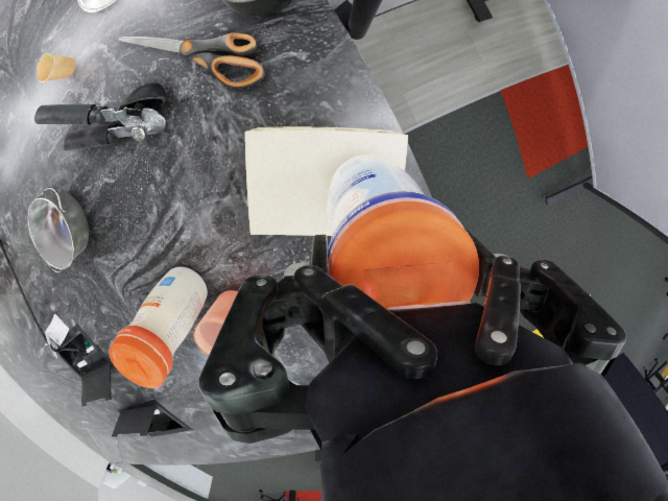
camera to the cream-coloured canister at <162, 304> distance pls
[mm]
~317 millimetres

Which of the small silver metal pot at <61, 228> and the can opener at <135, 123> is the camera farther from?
the small silver metal pot

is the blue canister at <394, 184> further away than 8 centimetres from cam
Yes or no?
yes

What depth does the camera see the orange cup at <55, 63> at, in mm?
~210 millimetres

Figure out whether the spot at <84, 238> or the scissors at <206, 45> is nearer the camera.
the scissors at <206, 45>

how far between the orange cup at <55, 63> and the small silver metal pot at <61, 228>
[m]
~0.279 metres

